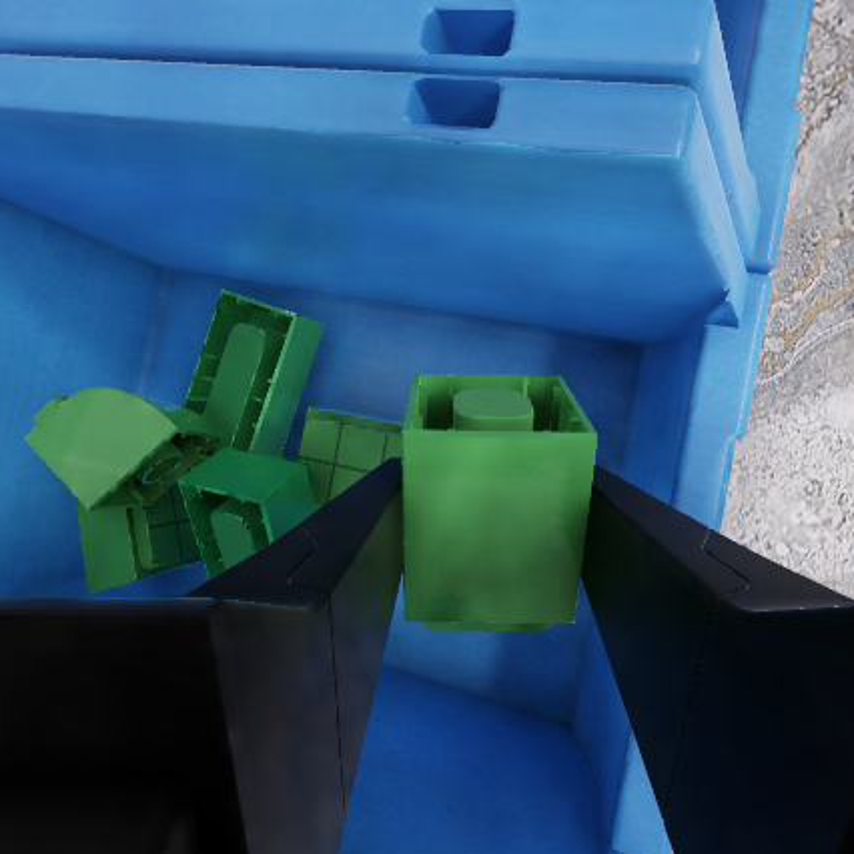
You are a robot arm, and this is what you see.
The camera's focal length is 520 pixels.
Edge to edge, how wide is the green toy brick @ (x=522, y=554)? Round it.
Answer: about 3 cm
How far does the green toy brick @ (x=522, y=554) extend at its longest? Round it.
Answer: about 5 cm
